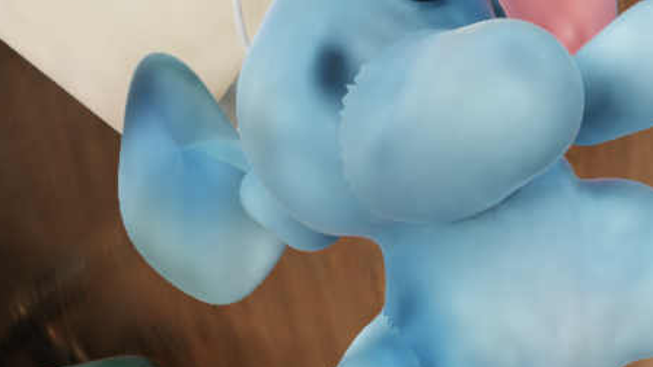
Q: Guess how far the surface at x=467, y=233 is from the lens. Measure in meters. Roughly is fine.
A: Approximately 0.08 m
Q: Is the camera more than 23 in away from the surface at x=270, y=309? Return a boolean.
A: False
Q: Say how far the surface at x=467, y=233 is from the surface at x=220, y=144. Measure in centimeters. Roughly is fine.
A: Approximately 4 cm
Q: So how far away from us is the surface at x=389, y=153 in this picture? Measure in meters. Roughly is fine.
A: Approximately 0.07 m
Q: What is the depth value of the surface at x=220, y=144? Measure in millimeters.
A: Approximately 104 mm
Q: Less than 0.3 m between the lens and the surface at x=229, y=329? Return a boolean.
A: True
